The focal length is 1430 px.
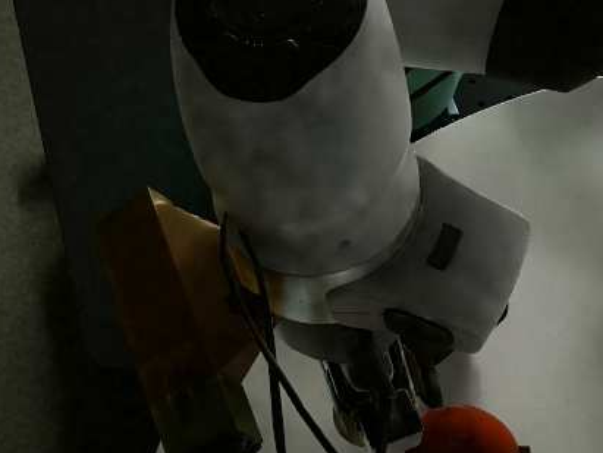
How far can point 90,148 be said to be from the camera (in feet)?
3.959

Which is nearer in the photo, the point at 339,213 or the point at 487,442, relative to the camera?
the point at 339,213

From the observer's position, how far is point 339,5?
493 mm

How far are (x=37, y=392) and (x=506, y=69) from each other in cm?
163.4

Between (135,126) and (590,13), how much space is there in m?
0.723

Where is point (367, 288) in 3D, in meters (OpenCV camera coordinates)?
(0.027, 0.026, 0.595)

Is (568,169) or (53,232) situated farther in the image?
(53,232)

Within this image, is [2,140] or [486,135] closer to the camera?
[486,135]

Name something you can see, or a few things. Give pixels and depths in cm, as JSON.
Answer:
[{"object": "leafy toy", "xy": [458, 444], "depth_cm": 85.7}]

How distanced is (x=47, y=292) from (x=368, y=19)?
1760 millimetres

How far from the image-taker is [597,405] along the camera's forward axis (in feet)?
3.153

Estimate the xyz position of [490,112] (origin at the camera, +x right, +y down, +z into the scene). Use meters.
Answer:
(0.143, -0.086, 1.088)

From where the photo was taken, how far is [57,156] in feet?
3.940

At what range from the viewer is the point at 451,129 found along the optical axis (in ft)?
3.534

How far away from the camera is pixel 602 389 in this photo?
3.174 feet

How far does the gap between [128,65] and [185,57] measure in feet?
2.515

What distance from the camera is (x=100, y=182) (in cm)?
118.9

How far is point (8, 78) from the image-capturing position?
241.3 cm
